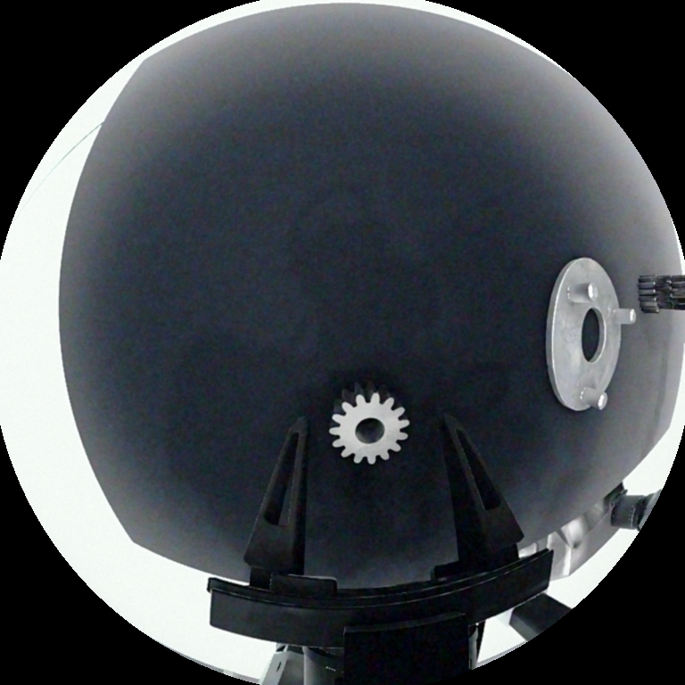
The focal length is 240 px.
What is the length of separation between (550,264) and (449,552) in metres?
0.277

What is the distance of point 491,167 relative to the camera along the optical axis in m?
0.127

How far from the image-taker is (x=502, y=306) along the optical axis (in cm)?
13.8

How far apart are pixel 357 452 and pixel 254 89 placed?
0.292 metres

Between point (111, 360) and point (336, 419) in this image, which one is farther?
point (111, 360)

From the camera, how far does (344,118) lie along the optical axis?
0.124m

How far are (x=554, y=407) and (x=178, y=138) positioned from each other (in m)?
0.398

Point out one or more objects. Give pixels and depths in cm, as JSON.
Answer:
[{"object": "smaller gear", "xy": [361, 408], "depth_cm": 11.7}, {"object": "round plate", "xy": [591, 383], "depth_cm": 13.6}]

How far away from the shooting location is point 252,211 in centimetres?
13.2

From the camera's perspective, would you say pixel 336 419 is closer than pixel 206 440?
Yes

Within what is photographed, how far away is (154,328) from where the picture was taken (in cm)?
13.8

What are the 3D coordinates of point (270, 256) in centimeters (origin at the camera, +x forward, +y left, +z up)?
(13.5, 4.3, 5.1)

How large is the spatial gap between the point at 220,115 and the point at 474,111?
22.0cm

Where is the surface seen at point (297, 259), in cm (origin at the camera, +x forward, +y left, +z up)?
(13.5, 2.6, 4.9)

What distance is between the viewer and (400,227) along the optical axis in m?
0.133

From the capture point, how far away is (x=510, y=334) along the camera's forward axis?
0.140 m

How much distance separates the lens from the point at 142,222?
130 mm
